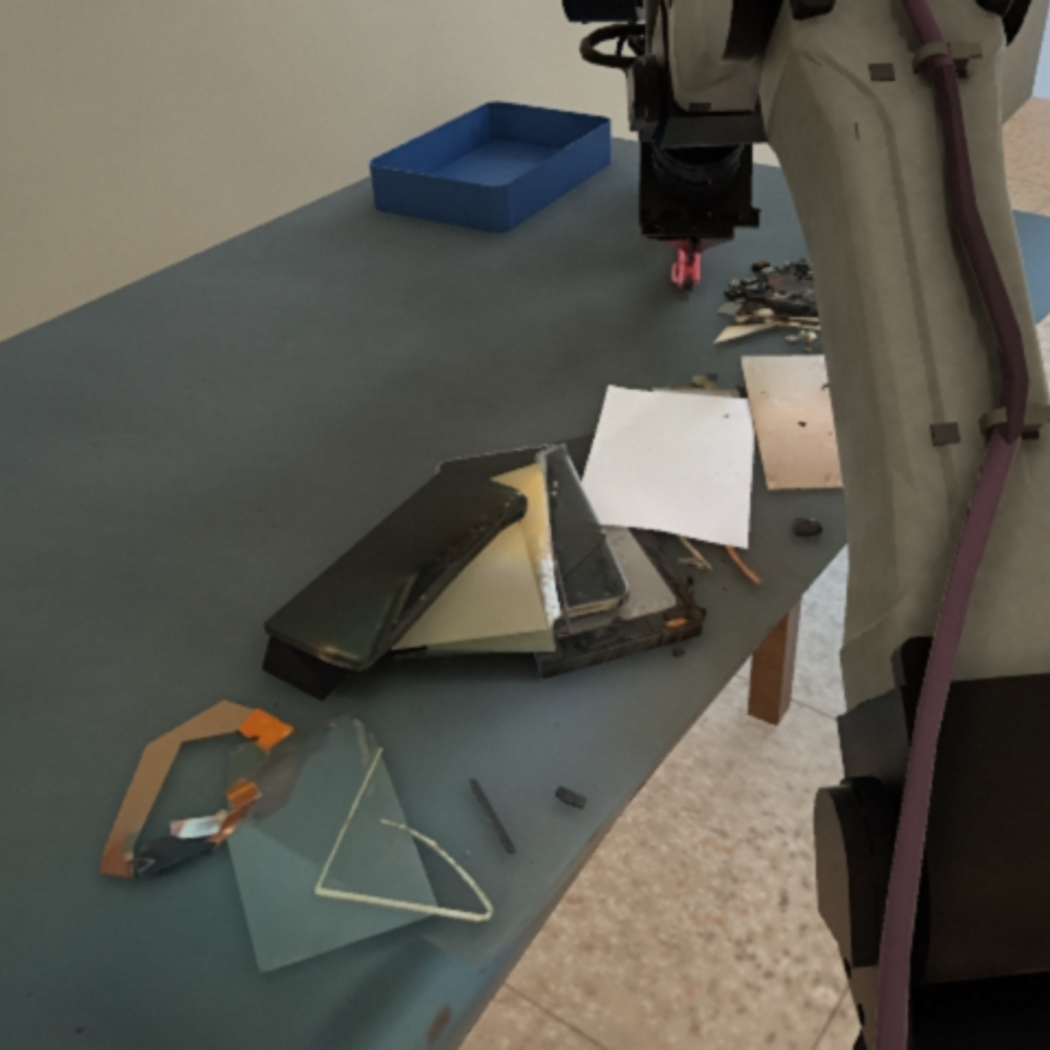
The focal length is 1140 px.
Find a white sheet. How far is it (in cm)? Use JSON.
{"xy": [712, 440], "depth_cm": 65.4}
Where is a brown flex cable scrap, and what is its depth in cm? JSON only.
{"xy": [117, 845], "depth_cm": 42.4}
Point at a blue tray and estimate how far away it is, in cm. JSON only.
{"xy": [480, 173], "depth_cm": 101.4}
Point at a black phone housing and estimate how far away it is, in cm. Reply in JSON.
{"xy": [462, 517], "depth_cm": 55.0}
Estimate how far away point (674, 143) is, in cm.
59.3
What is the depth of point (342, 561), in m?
0.522
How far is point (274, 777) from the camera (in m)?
0.450
